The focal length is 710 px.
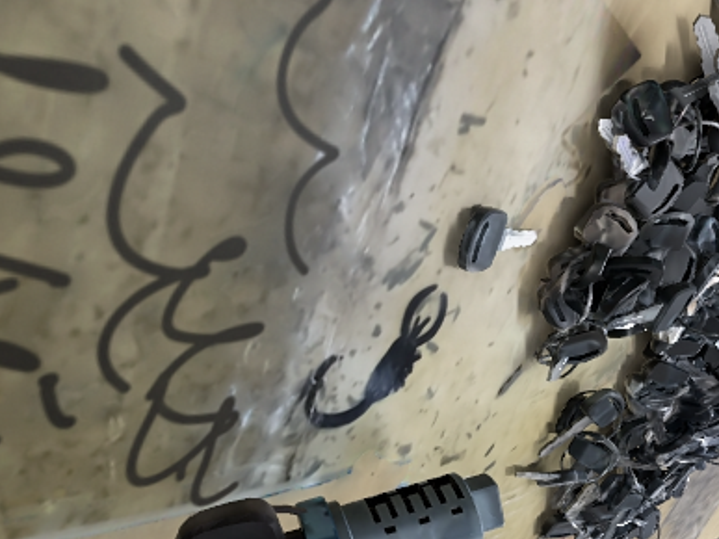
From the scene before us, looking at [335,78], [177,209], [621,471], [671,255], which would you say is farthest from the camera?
[621,471]

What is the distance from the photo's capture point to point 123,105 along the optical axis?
0.172 meters

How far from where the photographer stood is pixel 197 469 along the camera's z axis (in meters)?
0.238

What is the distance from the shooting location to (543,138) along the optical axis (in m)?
0.303

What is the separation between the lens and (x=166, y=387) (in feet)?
0.703

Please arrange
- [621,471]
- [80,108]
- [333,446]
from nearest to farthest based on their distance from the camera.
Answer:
[80,108]
[333,446]
[621,471]

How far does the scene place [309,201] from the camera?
0.748ft

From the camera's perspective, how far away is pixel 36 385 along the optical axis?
0.182 metres

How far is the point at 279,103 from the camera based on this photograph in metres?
0.206

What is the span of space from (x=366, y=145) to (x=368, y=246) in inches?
1.44

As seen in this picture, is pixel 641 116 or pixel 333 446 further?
pixel 641 116

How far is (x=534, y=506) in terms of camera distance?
0.453m

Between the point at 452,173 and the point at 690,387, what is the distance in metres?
0.275

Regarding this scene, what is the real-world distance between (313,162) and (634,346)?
29.6 centimetres

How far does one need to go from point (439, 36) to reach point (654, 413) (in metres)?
0.312

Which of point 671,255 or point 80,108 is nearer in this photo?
point 80,108

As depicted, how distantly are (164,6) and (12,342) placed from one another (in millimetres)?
92

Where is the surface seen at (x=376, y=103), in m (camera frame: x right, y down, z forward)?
(0.004, -0.051, 0.232)

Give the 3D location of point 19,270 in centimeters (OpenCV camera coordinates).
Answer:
(-8.5, 0.0, 16.7)

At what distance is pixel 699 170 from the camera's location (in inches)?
14.11

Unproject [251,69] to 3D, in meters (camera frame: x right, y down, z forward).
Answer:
(-0.030, -0.053, 0.195)

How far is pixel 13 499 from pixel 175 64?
13.0 cm
